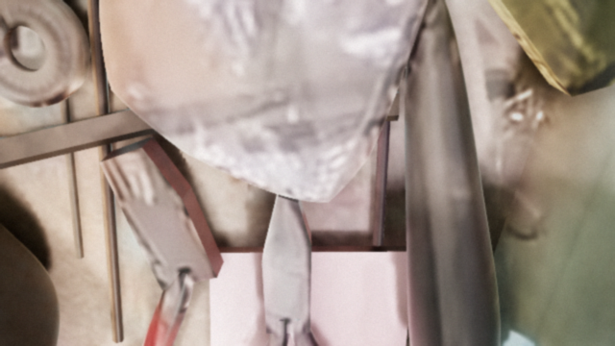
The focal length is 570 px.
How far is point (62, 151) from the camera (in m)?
0.135
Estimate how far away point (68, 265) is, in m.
0.153
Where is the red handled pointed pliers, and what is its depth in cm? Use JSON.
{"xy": [279, 270], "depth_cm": 14.1}
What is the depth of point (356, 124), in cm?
12.4
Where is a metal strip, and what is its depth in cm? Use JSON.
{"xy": [117, 126], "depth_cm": 13.2}
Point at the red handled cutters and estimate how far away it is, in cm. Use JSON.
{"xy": [143, 195], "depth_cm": 13.3}
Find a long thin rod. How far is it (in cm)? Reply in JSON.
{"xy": [113, 294], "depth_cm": 15.2}
